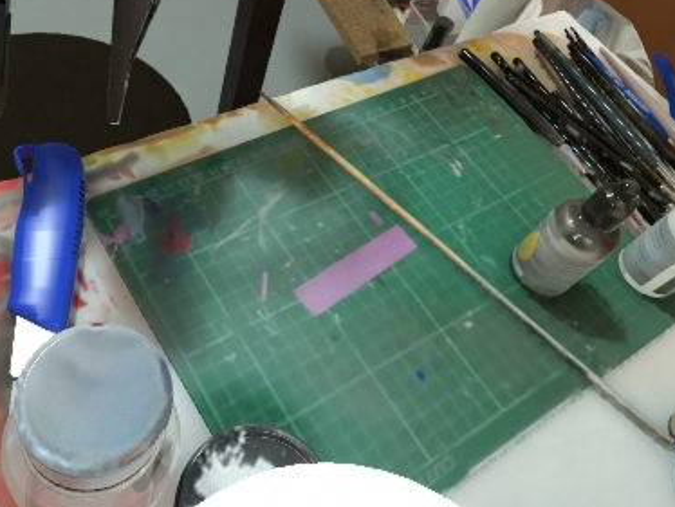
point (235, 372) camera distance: 32 centimetres.
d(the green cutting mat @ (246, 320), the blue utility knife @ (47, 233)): 11 centimetres.
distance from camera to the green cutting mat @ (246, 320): 33 centimetres.
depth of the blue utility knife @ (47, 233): 31 centimetres.
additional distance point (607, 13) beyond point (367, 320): 75 centimetres.
